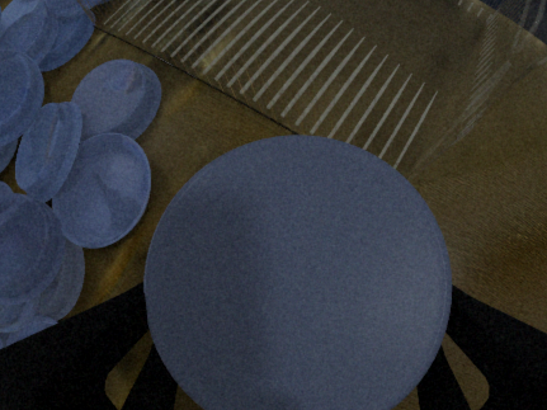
Is point (65, 273) set back farther from the camera than point (428, 250)? True or false?

True.

please estimate depth for point (127, 403)
Answer in a sentence.

Relative to the camera, point (127, 403) sits at a depth of 3.5in.

For this image, is point (272, 119) less than 13in away from the camera? True or false?

True.

Checking: how far is point (428, 250) from point (367, 395)? Answer in a sentence.

Between point (428, 250) and point (367, 395), the distance is 1.4in.

For this photo, is point (432, 368) or point (367, 395) closer to the camera? Answer in a sentence.

For point (432, 368) versus point (367, 395), closer to the camera is point (367, 395).

What distance separates point (273, 333) from the camera? Answer in a sentence.

In this image, the depth of point (273, 333) is roughly 2.8in.

Estimate, in the real 3D scene, the distance from point (432, 368) to point (273, 333). Answer in a sentence.

The estimated distance from point (273, 333) to point (432, 368) is 2.2in.

For the log: distance between point (272, 119) and point (127, 403)? Answer in a sentence.

The real-world distance between point (272, 119) and point (127, 403) is approximately 8.0in.

